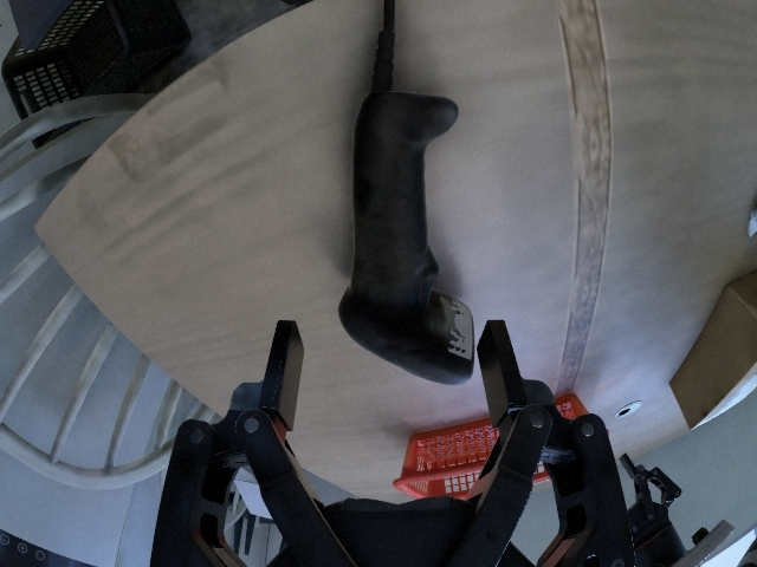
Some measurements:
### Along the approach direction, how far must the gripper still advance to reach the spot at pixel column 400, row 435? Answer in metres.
0.061 metres

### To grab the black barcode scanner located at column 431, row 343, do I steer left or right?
Right

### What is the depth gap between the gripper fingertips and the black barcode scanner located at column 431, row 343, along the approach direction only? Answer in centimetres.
1.9 centimetres

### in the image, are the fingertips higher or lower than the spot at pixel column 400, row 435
Higher

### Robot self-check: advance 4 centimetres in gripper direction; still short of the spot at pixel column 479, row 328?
Yes

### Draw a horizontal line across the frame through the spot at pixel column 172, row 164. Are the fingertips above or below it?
Below

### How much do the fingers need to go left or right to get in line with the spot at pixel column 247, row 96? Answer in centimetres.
Left: 7.5 centimetres

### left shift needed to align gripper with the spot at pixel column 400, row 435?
No

